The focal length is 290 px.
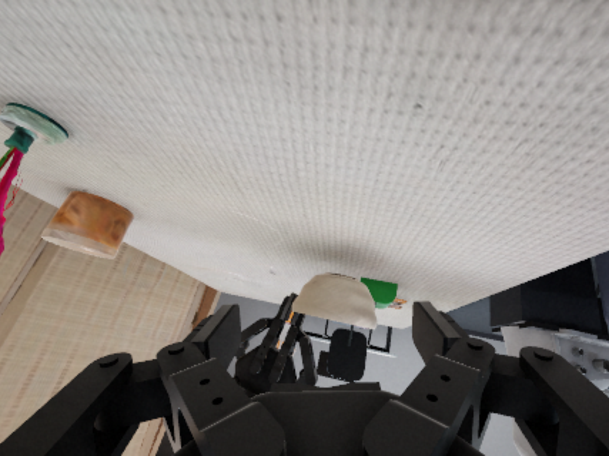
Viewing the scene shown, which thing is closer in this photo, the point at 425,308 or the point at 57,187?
the point at 425,308

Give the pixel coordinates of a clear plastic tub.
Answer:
[113,225]

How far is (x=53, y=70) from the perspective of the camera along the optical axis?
0.644 feet

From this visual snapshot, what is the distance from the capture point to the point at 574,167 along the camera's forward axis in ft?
0.512

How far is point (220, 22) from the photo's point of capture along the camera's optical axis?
0.443ft

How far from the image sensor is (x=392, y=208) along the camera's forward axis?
251 millimetres

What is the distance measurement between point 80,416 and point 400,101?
16.9 centimetres

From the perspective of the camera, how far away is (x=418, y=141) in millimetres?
170

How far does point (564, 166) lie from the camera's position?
15.7cm

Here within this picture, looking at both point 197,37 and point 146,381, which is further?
point 197,37

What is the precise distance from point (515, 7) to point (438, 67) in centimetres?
3.2

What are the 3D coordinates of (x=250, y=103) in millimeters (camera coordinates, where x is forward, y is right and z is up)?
(177, -32, 75)

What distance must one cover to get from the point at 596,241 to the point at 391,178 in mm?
181

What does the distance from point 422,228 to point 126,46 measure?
256mm

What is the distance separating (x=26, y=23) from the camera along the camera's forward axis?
0.166 m

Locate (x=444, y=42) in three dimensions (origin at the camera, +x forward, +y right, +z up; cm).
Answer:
(11.5, 5.8, 7.7)

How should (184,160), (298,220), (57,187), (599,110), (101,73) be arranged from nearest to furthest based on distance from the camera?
(599,110) < (101,73) < (184,160) < (298,220) < (57,187)

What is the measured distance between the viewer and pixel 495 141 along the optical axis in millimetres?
154
